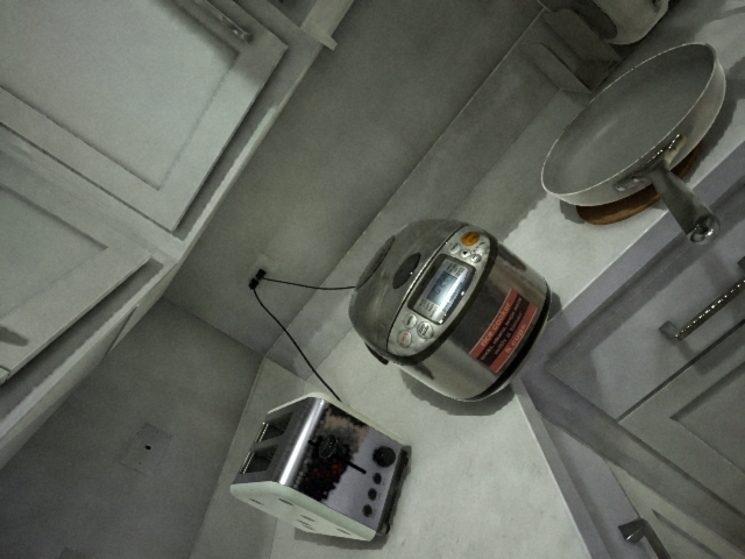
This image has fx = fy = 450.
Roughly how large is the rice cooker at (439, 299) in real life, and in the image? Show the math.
Real span ≈ 27.6 cm
Opposite edges: (368, 263), (535, 348)
Span in the image = √((535 - 368)² + (348 - 263)²) = 187 px
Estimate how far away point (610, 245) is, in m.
0.608
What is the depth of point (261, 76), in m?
0.795
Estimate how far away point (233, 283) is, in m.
1.322
